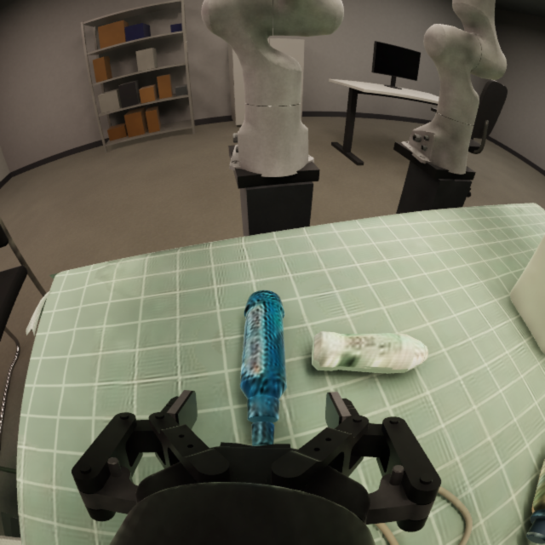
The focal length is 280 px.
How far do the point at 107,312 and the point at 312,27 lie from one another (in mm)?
549

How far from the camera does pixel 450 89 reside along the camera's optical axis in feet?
1.606

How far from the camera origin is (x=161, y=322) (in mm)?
308

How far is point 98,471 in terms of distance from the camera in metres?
0.072

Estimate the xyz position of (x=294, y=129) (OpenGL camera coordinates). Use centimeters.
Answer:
(4.2, 27.5, -49.1)

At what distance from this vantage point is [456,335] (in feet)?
0.948

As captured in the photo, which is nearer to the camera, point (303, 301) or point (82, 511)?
point (82, 511)

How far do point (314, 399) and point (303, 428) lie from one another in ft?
0.101

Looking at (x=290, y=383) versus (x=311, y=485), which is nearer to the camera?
(x=311, y=485)

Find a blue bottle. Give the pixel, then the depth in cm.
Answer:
(259, 375), 22.0 cm

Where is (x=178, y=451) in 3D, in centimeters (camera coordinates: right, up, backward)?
(-3.6, -6.9, -8.9)

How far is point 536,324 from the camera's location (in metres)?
0.267

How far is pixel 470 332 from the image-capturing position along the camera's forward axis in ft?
0.951

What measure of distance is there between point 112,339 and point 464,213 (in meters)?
0.667

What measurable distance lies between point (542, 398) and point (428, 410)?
18.0 cm

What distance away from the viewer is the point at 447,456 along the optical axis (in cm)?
19.0

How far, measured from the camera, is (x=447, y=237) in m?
0.432

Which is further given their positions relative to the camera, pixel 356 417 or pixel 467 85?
pixel 467 85
